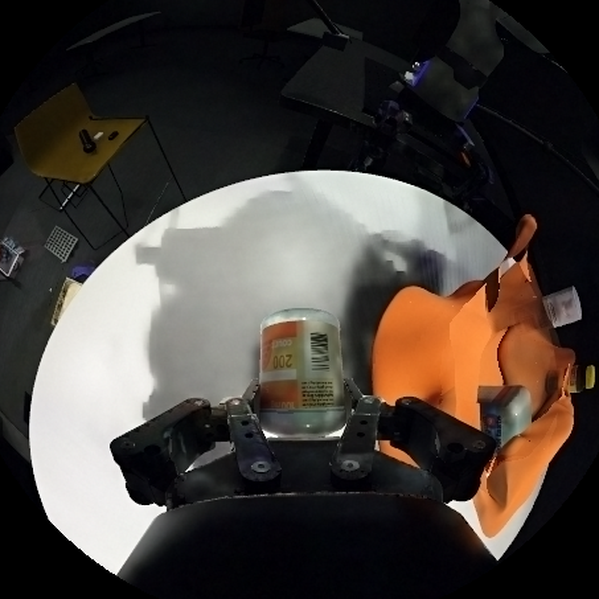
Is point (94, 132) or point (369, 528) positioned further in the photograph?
point (94, 132)

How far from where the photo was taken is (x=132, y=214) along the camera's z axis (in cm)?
118.9

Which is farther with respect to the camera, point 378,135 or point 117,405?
point 378,135

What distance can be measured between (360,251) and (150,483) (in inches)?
9.26

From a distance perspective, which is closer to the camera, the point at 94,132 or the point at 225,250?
the point at 225,250

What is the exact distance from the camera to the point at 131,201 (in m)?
1.204

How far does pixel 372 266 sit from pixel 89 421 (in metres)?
0.316

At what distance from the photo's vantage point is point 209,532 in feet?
0.062

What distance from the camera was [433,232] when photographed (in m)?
0.260

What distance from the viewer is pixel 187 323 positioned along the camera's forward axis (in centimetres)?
17.9

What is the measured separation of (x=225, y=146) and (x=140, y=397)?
6.096 ft

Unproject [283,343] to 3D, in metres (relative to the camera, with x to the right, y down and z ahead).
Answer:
(-0.009, 0.025, 0.136)

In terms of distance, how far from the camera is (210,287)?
0.190 meters

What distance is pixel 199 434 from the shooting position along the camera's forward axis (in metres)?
0.097

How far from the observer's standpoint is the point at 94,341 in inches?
6.10

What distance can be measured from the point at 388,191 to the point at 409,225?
0.052 metres

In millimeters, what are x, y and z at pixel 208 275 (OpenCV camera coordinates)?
(-79, -20, 192)
